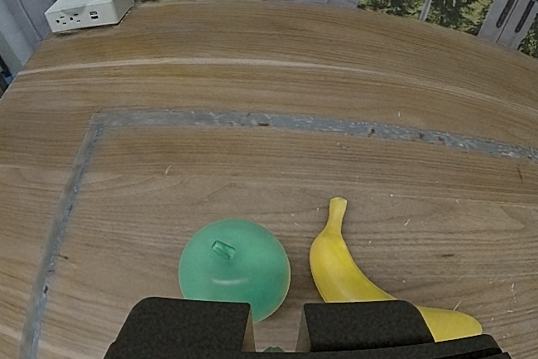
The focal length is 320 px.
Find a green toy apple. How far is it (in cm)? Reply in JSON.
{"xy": [255, 267], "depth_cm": 17.2}
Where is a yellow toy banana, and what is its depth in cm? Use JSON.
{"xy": [332, 267], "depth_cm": 22.1}
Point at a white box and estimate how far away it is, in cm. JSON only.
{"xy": [85, 14], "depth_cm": 38.7}
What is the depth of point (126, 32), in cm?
40.1
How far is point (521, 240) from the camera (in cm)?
26.7
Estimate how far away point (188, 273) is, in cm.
17.5
